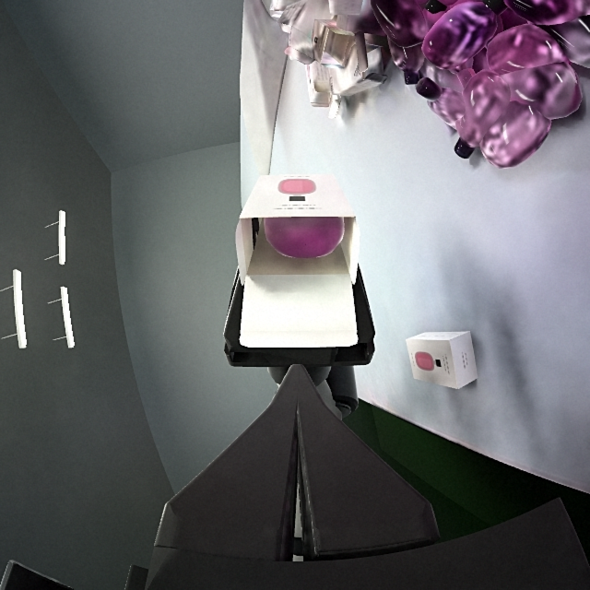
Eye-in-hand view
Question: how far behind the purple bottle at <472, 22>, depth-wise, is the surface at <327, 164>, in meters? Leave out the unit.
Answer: 0.377

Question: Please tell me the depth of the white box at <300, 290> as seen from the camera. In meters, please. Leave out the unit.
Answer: 0.126

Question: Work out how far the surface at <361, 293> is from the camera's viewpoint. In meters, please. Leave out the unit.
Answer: 0.161

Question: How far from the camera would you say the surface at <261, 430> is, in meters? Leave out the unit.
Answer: 0.060

